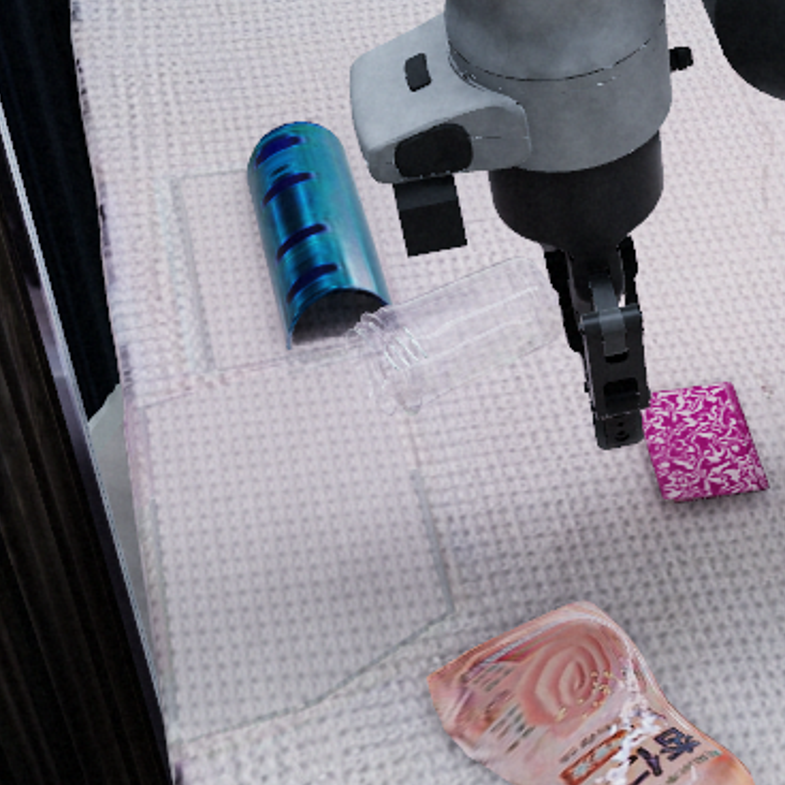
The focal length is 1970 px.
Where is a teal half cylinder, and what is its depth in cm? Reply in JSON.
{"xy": [299, 212], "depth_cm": 120.7}
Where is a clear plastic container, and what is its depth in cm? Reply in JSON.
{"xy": [478, 331], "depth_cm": 111.9}
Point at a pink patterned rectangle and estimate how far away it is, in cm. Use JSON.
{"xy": [700, 434], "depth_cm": 112.1}
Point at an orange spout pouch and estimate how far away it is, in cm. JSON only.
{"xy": [585, 747], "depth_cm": 96.0}
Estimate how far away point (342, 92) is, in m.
1.356
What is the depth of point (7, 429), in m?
1.084
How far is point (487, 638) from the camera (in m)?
1.027
